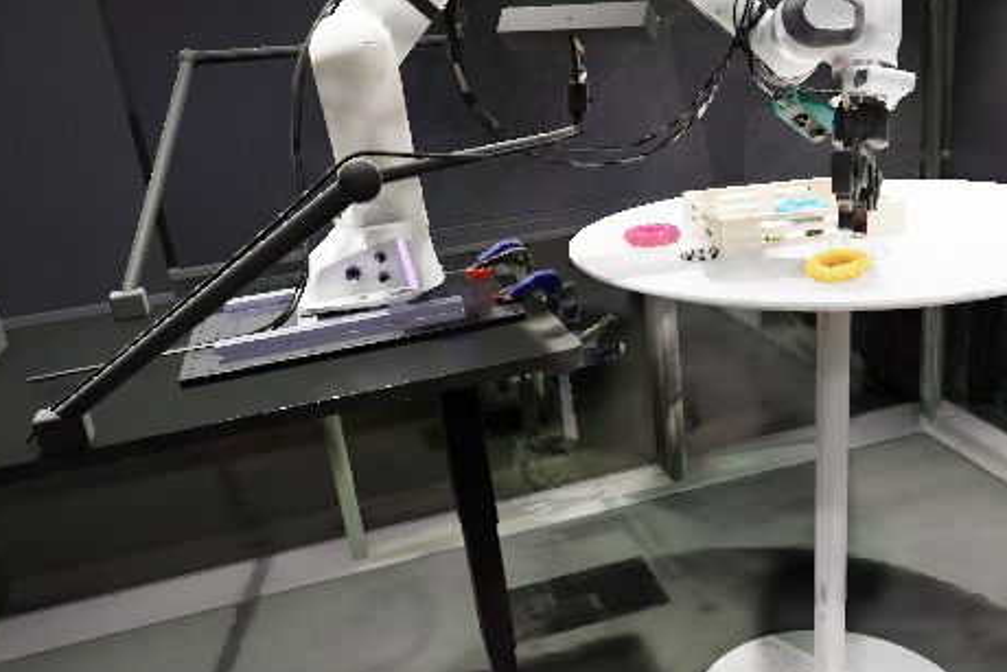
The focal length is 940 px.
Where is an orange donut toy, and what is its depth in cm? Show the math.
Pixel: (848, 259)
Endpoints: (805, 265), (870, 265)
Apparent size = 870 - 805 = 65 px
True size ≈ 8.5 cm
Depth = focal length × true size / apparent size = 940 × 8.5 / 65 = 122.9 cm
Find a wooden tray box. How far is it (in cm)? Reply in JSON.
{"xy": [749, 228], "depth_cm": 146.9}
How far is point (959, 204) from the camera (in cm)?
168.3
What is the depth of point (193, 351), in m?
1.30
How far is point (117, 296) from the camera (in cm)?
152.0
